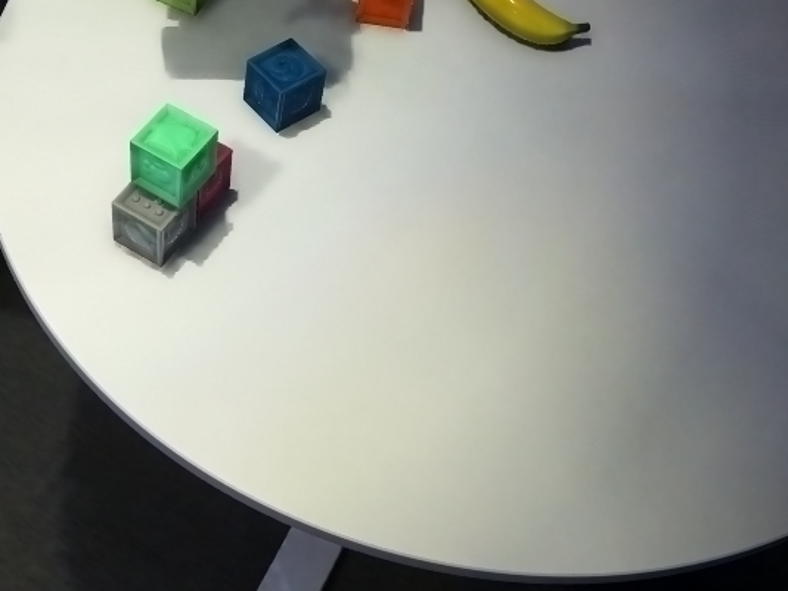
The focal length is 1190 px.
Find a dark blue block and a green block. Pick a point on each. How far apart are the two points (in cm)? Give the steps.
Dark blue block: pixel (270, 73), depth ≈ 112.2 cm
Green block: pixel (171, 152), depth ≈ 99.3 cm
Difference across the image ≈ 13.0 cm
Depth difference = 112.2 − 99.3 = 12.9 cm
Total distance = √(difference across the image² + depth difference²) = √(13.0² + 12.9²) = 18.3 cm
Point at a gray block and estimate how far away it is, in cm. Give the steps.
Pixel: (133, 214)
Opposite edges: (146, 258), (156, 196)
Size in pixels = √((156 − 146)² + (258 − 196)²) = 63 px
Actual size ≈ 5.8 cm
Depth = focal length × actual size ÷ size in pixels = 1190 × 5.8 ÷ 63 = 109.6 cm
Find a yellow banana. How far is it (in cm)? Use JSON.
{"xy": [518, 9], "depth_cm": 120.8}
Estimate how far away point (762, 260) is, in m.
1.09
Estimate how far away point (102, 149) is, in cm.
112.8
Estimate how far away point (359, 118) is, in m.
1.16
